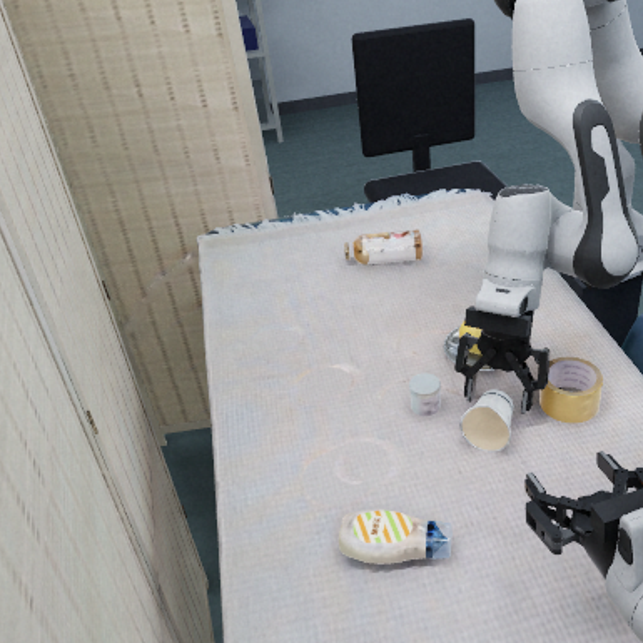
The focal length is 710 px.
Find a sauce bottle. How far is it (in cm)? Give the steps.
Location: (399, 543)
Opposite edges: (339, 536), (432, 536)
Apparent size = 432 - 339 = 93 px
Physical size ~ 11.9 cm
Distance from the camera = focal length * physical size / apparent size = 710 * 11.9 / 93 = 90.8 cm
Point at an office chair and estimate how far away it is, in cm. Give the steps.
Location: (421, 94)
Opposite edges: (359, 119), (475, 109)
Apparent size = sqrt((475 - 359)**2 + (119 - 109)**2) = 116 px
Physical size ~ 43.7 cm
Distance from the camera = focal length * physical size / apparent size = 710 * 43.7 / 116 = 267.5 cm
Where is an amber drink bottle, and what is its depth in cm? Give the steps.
Location: (388, 241)
Opposite edges: (354, 250), (422, 244)
Apparent size = sqrt((422 - 354)**2 + (250 - 244)**2) = 68 px
Physical size ~ 14.3 cm
Distance from the camera = focal length * physical size / apparent size = 710 * 14.3 / 68 = 149.3 cm
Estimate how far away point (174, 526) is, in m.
1.426
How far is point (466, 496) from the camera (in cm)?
99.1
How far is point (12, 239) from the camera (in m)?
0.719
